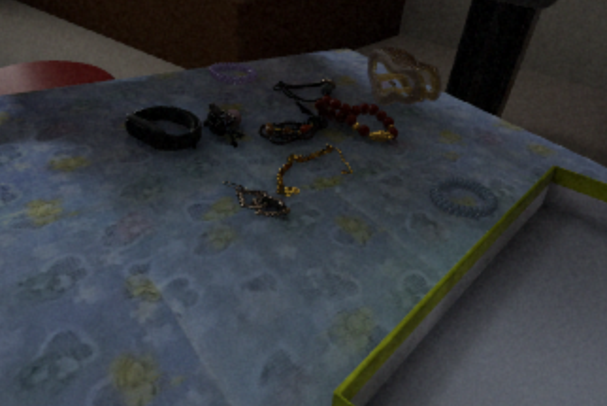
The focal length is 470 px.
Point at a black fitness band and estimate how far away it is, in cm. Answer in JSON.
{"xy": [144, 133], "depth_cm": 38.7}
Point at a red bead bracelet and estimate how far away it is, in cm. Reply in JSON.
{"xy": [349, 114], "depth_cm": 44.9}
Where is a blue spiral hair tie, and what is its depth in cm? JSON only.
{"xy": [477, 212], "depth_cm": 35.6}
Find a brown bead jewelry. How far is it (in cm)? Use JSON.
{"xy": [287, 133], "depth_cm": 41.8}
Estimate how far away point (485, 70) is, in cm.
81.6
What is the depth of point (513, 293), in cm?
29.3
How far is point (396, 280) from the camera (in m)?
0.29
